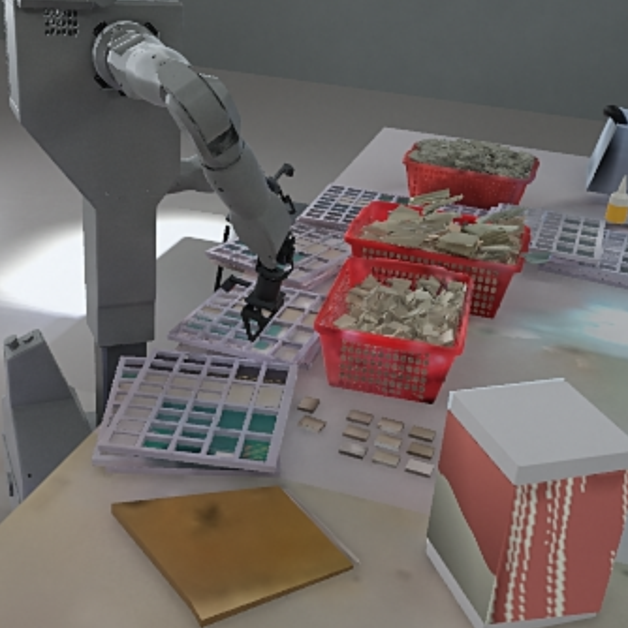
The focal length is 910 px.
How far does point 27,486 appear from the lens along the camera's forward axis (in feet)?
7.643

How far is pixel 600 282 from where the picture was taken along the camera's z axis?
290.1cm

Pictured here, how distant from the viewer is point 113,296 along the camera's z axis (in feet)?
7.721

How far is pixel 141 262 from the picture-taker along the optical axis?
7.697 ft

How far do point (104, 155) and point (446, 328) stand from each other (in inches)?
36.34

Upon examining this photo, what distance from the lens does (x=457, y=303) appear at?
226.2 cm

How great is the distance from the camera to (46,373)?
241.9 cm

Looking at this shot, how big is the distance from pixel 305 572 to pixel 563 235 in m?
1.865

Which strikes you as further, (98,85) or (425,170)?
(425,170)

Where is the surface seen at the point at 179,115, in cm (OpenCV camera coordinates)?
(-23.9, -35.3, 161.3)

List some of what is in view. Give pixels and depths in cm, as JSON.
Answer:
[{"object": "red basket", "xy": [502, 279], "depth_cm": 250.5}, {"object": "flat brown box", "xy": [243, 563], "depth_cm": 154.9}]

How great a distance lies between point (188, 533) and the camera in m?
1.604

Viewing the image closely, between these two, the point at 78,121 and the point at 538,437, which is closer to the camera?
the point at 538,437

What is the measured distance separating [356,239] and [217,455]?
957 millimetres

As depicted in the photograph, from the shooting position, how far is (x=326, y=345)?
2.089m

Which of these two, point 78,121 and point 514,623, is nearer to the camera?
point 514,623

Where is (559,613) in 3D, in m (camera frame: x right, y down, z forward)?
(0.402, 0.491, 1.486)

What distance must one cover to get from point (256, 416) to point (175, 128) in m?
0.767
